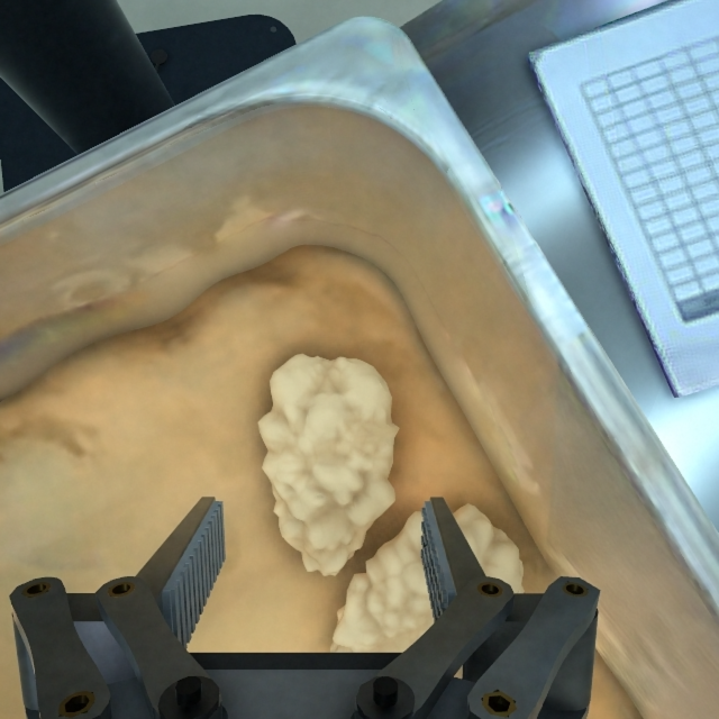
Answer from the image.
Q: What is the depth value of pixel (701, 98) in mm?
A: 318
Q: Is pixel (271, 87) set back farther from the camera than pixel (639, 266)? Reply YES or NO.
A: NO
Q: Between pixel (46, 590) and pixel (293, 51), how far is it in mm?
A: 161
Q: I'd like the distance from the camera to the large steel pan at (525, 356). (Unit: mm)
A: 181
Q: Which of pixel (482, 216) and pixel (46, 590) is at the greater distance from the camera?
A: pixel (482, 216)
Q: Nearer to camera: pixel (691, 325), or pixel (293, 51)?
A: pixel (293, 51)
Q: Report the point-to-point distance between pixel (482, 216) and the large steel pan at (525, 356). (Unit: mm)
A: 47
